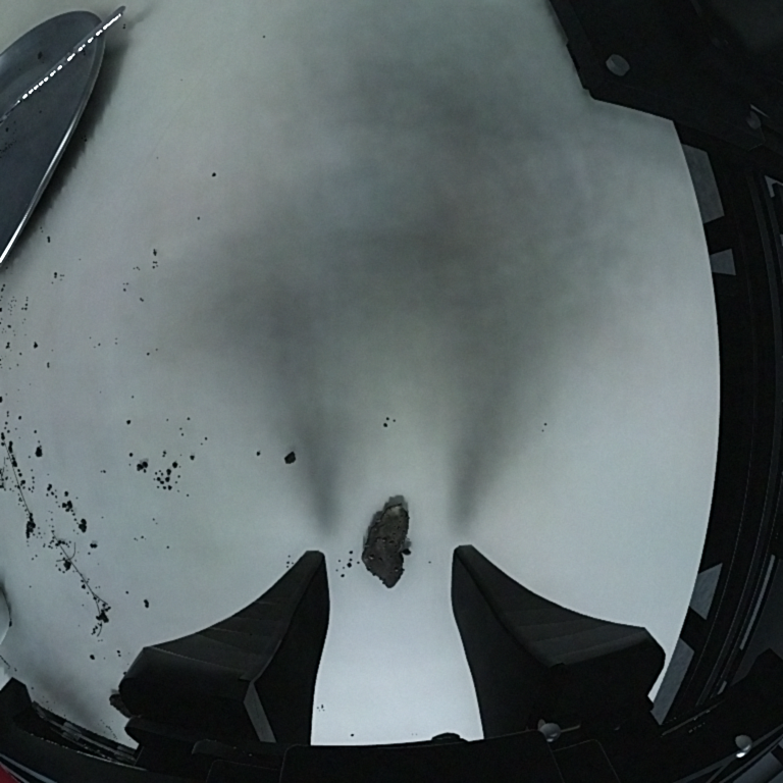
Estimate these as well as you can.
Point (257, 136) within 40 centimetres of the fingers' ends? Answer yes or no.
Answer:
yes
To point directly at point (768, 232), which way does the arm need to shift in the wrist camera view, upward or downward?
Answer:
up
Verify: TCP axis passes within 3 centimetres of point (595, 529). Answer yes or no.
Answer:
no
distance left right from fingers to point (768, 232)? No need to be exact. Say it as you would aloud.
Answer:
twenty-five centimetres to the right
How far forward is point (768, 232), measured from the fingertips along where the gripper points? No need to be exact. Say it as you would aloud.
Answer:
five centimetres
